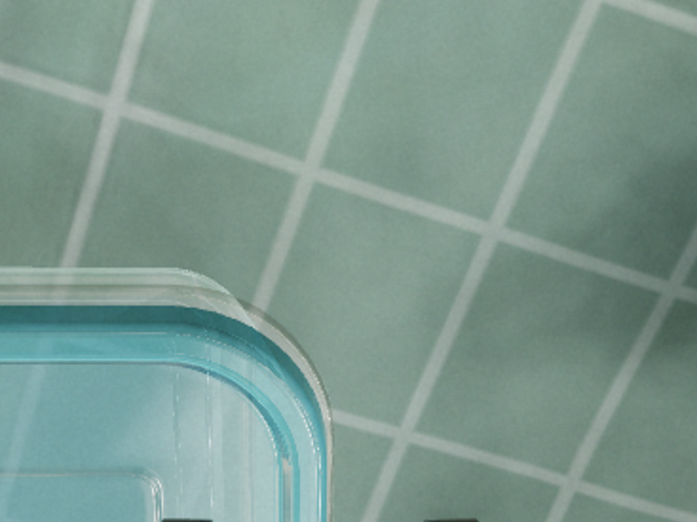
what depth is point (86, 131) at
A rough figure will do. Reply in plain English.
Estimated at 6 inches.

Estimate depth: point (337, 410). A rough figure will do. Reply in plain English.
7 inches from the camera.

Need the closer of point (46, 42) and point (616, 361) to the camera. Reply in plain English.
It looks like point (46, 42) is nearer.

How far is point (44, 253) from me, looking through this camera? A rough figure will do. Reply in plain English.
Roughly 7 inches.

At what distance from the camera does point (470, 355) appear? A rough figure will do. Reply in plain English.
Close to 7 inches.

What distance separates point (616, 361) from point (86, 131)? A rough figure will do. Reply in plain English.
~5 inches

